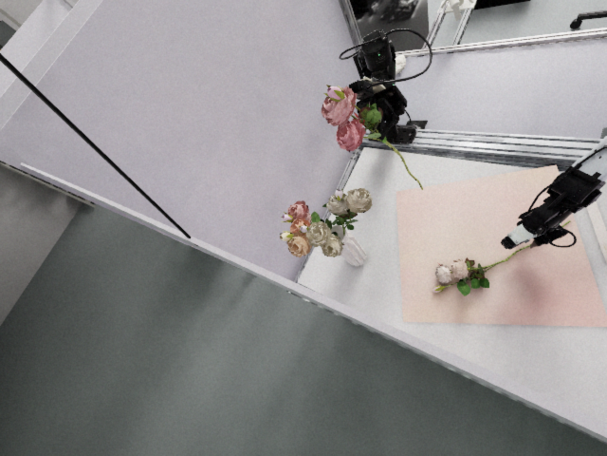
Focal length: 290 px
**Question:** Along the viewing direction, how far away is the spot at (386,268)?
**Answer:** 109.1 centimetres.

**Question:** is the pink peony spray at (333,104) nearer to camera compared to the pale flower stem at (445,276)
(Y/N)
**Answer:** Y.

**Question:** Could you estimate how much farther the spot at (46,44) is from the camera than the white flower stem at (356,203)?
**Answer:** 31.7 centimetres.

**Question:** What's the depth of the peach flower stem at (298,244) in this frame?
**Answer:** 75.8 centimetres.

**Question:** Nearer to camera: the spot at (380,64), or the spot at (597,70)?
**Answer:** The spot at (380,64).

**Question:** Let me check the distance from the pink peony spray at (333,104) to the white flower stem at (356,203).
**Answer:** 27.8 centimetres.

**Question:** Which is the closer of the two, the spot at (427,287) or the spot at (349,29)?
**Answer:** The spot at (427,287).

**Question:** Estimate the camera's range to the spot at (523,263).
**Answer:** 90.2 centimetres.

